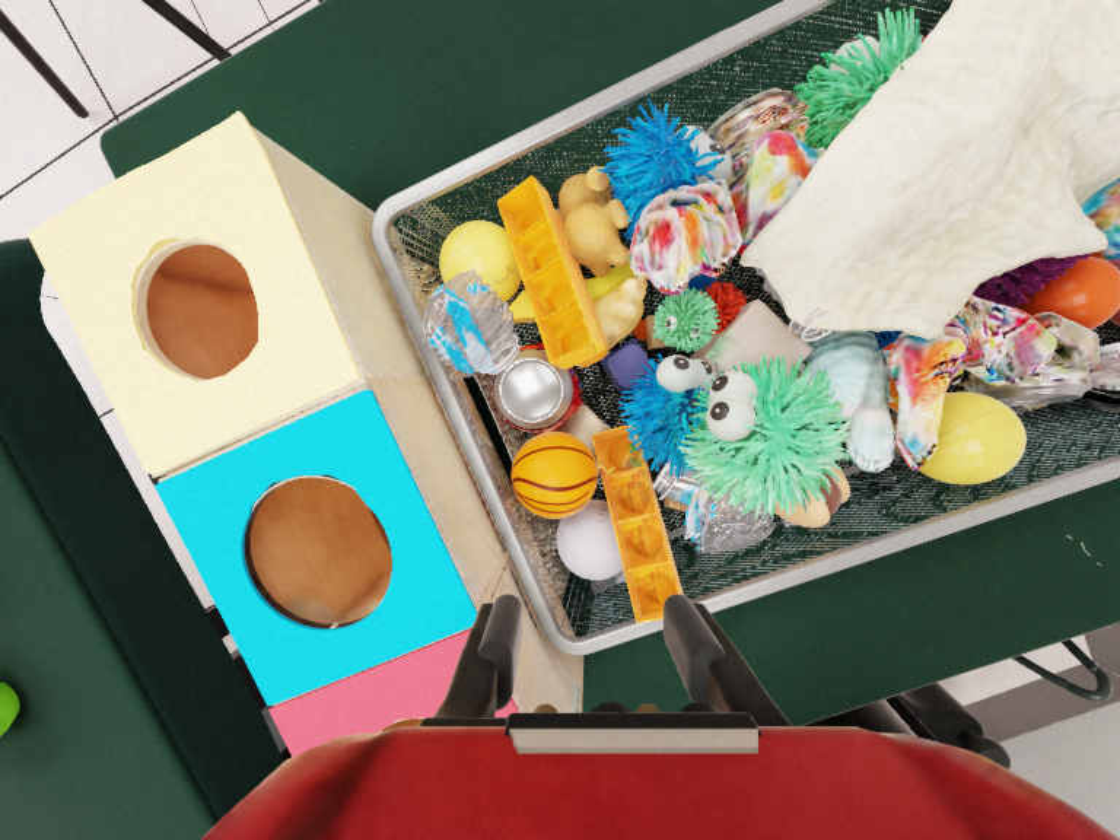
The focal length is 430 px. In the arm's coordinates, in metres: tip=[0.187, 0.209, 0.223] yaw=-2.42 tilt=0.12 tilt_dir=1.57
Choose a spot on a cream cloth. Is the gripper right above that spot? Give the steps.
Cream cloth: at (920, 181)
Going straight down, the gripper lands at: (592, 489)
Error right in the image ~ 0.170 m
Error up in the image ~ 0.177 m
Image right, in the arm's axes = (cos(yaw), sin(yaw)) = (cos(-2.42), sin(-2.42)) = (-0.751, -0.661)
Image up, in the arm's axes = (-sin(yaw), cos(yaw)) = (0.661, -0.751)
Move = error right * image right + error up * image up = 0.170 * (-0.751, -0.661) + 0.177 * (0.661, -0.751) = (-0.011, -0.245) m
Target = tip + move = (0.187, 0.209) + (-0.011, -0.245) = (0.176, -0.036) m
Length of the move = sqrt((-0.011)**2 + (-0.245)**2) = 0.245 m
Lined up (within 0.02 m)? 0.245 >= 0.02, so no
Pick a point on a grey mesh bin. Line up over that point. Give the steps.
Grey mesh bin: at (645, 86)
Going straight down, the gripper lands at: (592, 489)
Error right in the image ~ 0.029 m
Error up in the image ~ 0.241 m
Image right, in the arm's axes = (cos(yaw), sin(yaw)) = (cos(-2.42), sin(-2.42)) = (-0.751, -0.661)
Image up, in the arm's axes = (-sin(yaw), cos(yaw)) = (0.661, -0.751)
Move = error right * image right + error up * image up = 0.029 * (-0.751, -0.661) + 0.241 * (0.661, -0.751) = (0.138, -0.200) m
Target = tip + move = (0.187, 0.209) + (0.138, -0.200) = (0.325, 0.009) m
Length of the move = sqrt(0.138**2 + (-0.200)**2) = 0.243 m
Already lined up (within 0.02 m)? 0.243 >= 0.02, so no
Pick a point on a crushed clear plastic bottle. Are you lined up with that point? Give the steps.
Crushed clear plastic bottle: at (465, 318)
Going straight down, the gripper lands at: (592, 489)
Error right in the image ~ -0.079 m
Error up in the image ~ 0.111 m
Image right, in the arm's axes = (cos(yaw), sin(yaw)) = (cos(-2.42), sin(-2.42)) = (-0.751, -0.661)
Image up, in the arm's axes = (-sin(yaw), cos(yaw)) = (0.661, -0.751)
Move = error right * image right + error up * image up = -0.079 * (-0.751, -0.661) + 0.111 * (0.661, -0.751) = (0.133, -0.031) m
Target = tip + move = (0.187, 0.209) + (0.133, -0.031) = (0.320, 0.178) m
Length of the move = sqrt(0.133**2 + (-0.031)**2) = 0.137 m
Lined up (within 0.02 m)? 0.137 >= 0.02, so no
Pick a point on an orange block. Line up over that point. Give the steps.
Orange block: at (562, 325)
Going straight down, the gripper lands at: (592, 489)
Error right in the image ~ -0.020 m
Error up in the image ~ 0.109 m
Image right, in the arm's axes = (cos(yaw), sin(yaw)) = (cos(-2.42), sin(-2.42)) = (-0.751, -0.661)
Image up, in the arm's axes = (-sin(yaw), cos(yaw)) = (0.661, -0.751)
Move = error right * image right + error up * image up = -0.020 * (-0.751, -0.661) + 0.109 * (0.661, -0.751) = (0.087, -0.069) m
Target = tip + move = (0.187, 0.209) + (0.087, -0.069) = (0.274, 0.140) m
Length of the move = sqrt(0.087**2 + (-0.069)**2) = 0.111 m
Already lined up (within 0.02 m)? 0.111 >= 0.02, so no
